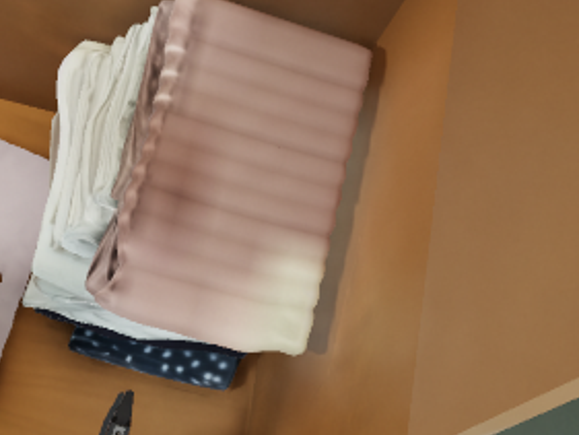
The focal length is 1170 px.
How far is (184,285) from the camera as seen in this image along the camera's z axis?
1.187 m

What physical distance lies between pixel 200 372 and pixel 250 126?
1.377ft

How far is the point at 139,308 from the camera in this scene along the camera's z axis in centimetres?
117.3

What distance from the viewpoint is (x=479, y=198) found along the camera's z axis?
3.055ft

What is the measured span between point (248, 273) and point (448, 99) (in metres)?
0.278

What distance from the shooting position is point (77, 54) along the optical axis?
1.410 m

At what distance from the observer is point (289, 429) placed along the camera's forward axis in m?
1.330

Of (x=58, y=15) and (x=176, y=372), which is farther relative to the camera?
(x=176, y=372)

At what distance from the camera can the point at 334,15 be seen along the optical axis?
1.352 metres

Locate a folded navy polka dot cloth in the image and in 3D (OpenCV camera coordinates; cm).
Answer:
[184,370], at (-13.6, 19.9, 151.9)

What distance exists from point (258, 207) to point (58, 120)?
364mm

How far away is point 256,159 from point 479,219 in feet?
1.198

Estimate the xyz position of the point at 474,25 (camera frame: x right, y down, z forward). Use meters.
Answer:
(0.159, -0.166, 1.051)

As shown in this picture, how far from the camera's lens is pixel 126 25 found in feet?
4.671

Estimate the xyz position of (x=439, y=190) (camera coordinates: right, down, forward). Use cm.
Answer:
(12.8, -2.3, 102.8)

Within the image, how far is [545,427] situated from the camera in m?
2.285

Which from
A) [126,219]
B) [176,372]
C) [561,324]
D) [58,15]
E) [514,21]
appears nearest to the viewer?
[561,324]

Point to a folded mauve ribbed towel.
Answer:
(202, 250)

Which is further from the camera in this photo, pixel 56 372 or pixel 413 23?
pixel 56 372

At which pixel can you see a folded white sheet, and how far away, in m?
[89,223], 1.276 m
